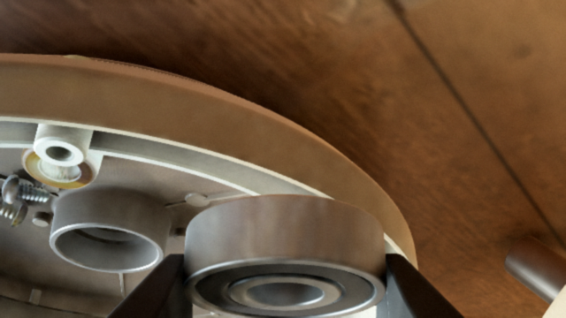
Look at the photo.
1. Left or right: which way must the jaws travel to line up with the silver screw at (9,191)?
left
2. How much approach distance remains between the fingertips and the silver screw at (9,191)?
3 inches
